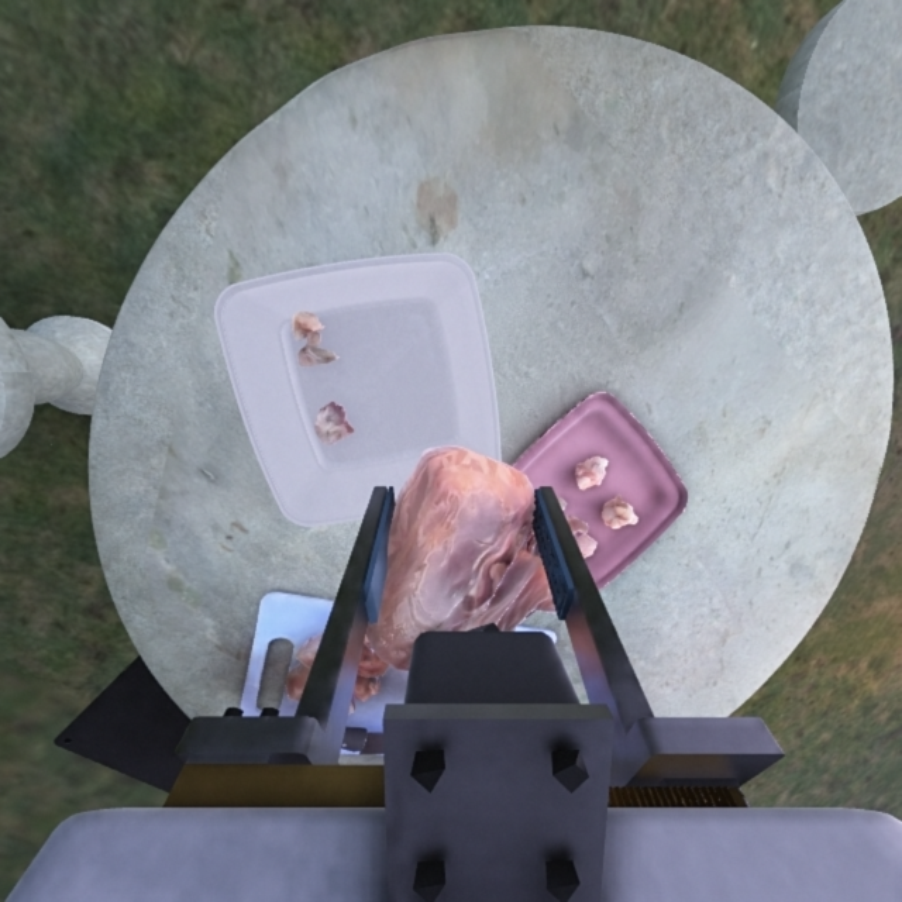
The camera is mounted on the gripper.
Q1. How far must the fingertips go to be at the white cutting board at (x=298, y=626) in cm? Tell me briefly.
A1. 26.7 cm from the fingertips.

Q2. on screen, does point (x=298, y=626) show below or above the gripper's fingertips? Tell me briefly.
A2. Point (x=298, y=626) appears below the gripper's fingertips in the frame.

